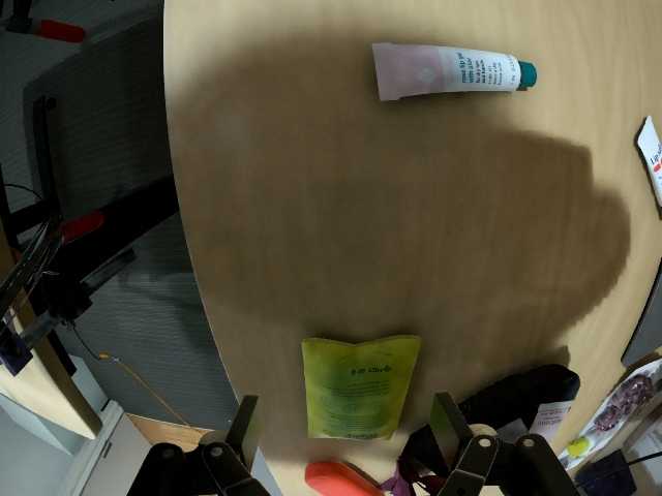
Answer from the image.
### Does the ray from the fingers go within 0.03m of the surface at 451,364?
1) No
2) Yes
1

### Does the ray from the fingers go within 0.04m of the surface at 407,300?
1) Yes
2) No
2

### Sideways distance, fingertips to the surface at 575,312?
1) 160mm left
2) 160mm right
2

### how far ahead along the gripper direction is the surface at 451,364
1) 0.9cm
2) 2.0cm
2

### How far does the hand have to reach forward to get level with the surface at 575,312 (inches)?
0.5in

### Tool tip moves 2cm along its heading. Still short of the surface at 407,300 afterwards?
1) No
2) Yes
1

